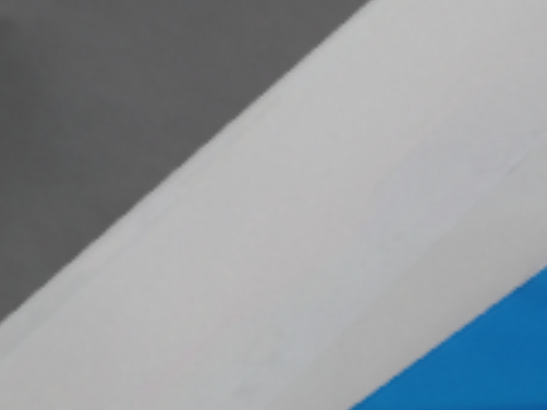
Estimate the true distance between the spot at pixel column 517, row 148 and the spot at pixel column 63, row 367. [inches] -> 10.3
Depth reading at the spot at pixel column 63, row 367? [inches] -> 30.4
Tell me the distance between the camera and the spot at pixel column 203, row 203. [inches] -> 32.1
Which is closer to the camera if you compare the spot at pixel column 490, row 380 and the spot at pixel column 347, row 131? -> spot at pixel column 490, row 380
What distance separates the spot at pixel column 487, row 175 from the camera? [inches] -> 31.2
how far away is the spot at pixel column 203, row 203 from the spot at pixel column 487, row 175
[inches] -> 6.0
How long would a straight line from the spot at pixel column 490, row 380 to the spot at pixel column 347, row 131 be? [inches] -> 9.0
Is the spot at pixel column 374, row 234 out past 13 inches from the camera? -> yes
